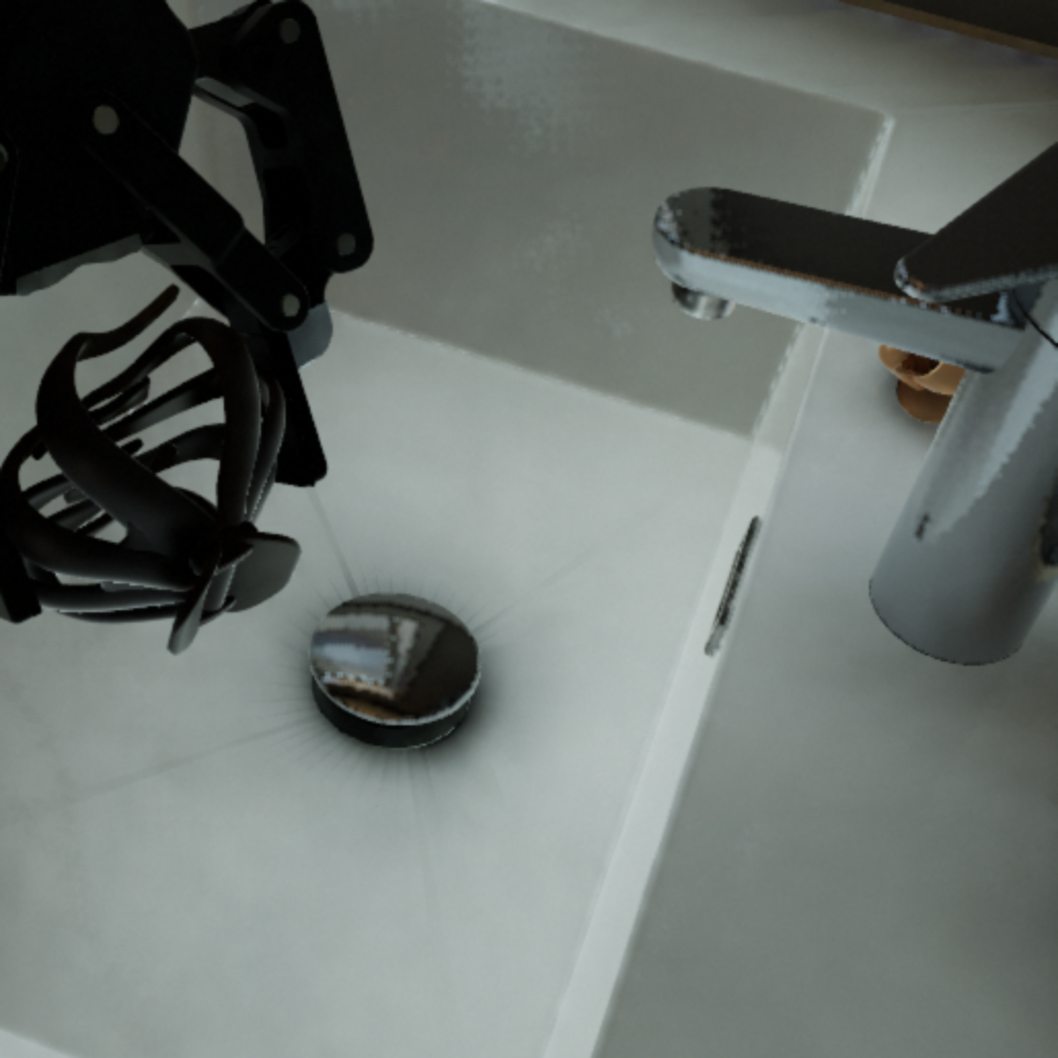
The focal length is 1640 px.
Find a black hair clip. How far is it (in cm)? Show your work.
Pixel: (179, 557)
Edges: (18, 550), (285, 411)
Span in pixels = √((285 - 18)² + (550 - 411)²) = 301 px
Real span ≈ 6.7 cm
Depth = focal length · real span / span in pixels = 1640 · 6.7 / 301 = 36.5 cm
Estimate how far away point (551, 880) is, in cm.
57.5
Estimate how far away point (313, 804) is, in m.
0.592
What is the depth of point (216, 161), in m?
0.765
